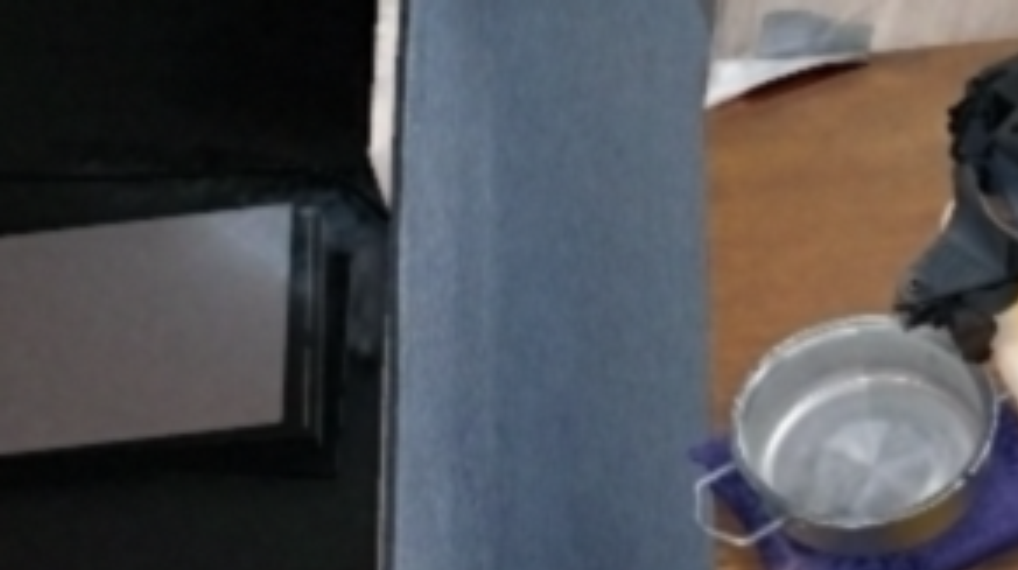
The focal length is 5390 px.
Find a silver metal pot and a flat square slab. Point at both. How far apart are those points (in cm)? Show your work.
Silver metal pot: pixel (893, 407), depth ~ 203.1 cm
Flat square slab: pixel (257, 375), depth ~ 206.4 cm
Gap across the image ~ 24.4 cm
Depth gap = 206.4 - 203.1 = 3.3 cm
Straight-line distance = sqrt(gap across the image**2 + depth gap**2) = sqrt(24.4**2 + 3.3**2) = 24.6 cm
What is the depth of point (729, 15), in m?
2.15
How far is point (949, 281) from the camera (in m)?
1.89
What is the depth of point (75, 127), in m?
2.17
